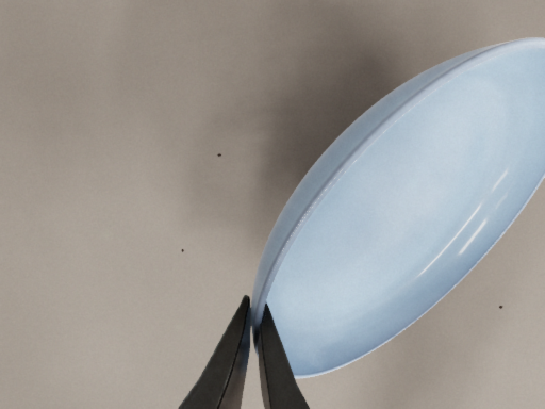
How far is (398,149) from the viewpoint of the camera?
12.5 cm

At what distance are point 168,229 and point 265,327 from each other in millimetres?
137

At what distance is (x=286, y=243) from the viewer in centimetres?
8.6

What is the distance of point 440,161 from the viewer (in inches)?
5.82

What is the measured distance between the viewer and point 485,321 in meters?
0.30

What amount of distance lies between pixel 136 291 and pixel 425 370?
0.30m

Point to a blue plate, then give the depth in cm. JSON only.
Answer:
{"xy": [420, 193], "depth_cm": 15.7}

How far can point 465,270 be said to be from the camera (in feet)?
0.69

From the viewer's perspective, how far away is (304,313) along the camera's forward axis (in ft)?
0.56

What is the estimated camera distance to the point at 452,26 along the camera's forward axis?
23.1 cm

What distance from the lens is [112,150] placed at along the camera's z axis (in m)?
0.20

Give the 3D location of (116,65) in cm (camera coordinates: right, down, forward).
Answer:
(-10.4, -9.3, 18.7)

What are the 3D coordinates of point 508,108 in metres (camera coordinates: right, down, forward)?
(0.120, -0.049, 0.142)

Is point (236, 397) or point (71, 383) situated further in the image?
point (71, 383)

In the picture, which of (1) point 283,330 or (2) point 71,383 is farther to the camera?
(2) point 71,383

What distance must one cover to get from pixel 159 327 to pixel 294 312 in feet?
0.42

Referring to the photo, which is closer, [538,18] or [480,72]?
[480,72]

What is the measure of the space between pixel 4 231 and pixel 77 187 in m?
0.06
